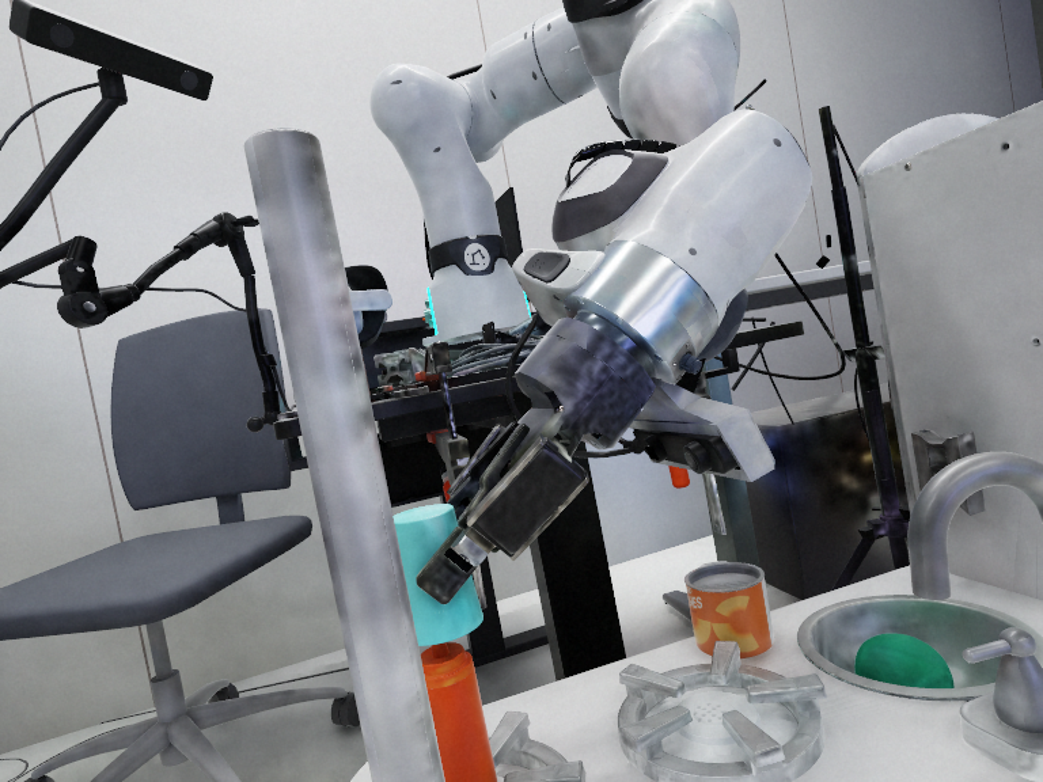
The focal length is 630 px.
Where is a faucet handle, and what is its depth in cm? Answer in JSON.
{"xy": [1020, 709], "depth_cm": 35.1}
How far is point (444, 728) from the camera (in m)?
0.360
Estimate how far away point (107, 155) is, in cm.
162.8
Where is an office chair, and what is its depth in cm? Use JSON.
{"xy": [200, 393], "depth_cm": 144.8}
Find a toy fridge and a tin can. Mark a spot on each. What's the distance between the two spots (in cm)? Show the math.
Toy fridge: pixel (898, 151), depth: about 61.6 cm
Tin can: pixel (744, 618), depth: about 50.6 cm
Offset across the image: about 45.5 cm
Depth offset = 61.6 - 50.6 = 11.0 cm
Straight-line distance = sqrt(offset across the image^2 + depth offset^2) = sqrt(45.5^2 + 11.0^2) = 46.8 cm
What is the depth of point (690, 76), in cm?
56.3
